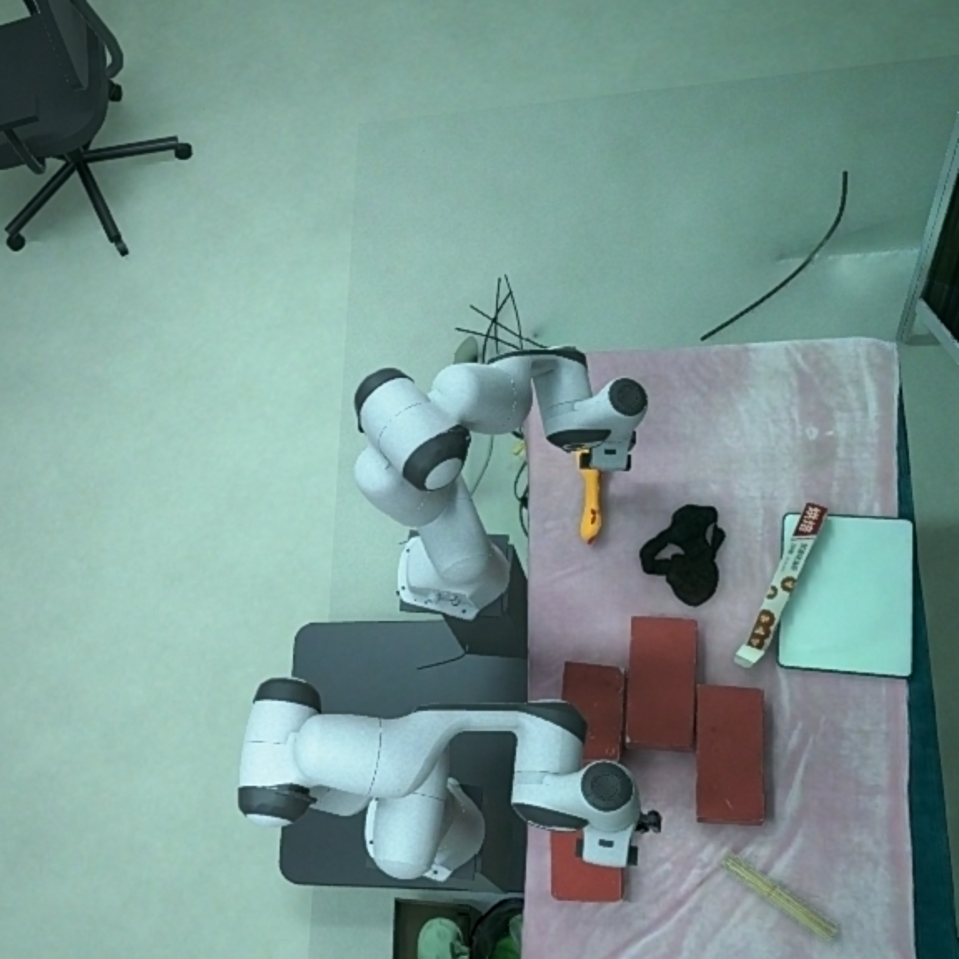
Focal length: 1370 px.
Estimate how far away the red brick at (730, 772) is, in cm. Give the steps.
True size ≈ 24.3 cm
Endpoints: (730, 685), (730, 824)
Size in the image = 824 - 685 = 139 px
Depth = focal length · true size / size in the image = 1370 · 24.3 / 139 = 239.5 cm
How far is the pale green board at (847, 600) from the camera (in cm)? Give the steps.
True size ≈ 30.6 cm
Endpoints: (844, 673), (851, 514)
Size in the image = √((851 - 844)² + (673 - 514)²) = 159 px
Depth = focal length · true size / size in the image = 1370 · 30.6 / 159 = 263.7 cm
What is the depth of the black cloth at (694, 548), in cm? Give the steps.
True size ≈ 16.0 cm
Endpoints: (667, 583), (717, 519)
Size in the image = √((717 - 667)² + (583 - 519)²) = 81 px
Depth = focal length · true size / size in the image = 1370 · 16.0 / 81 = 270.6 cm
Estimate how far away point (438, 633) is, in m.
3.28
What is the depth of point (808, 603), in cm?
252.7
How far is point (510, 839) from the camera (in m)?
2.84
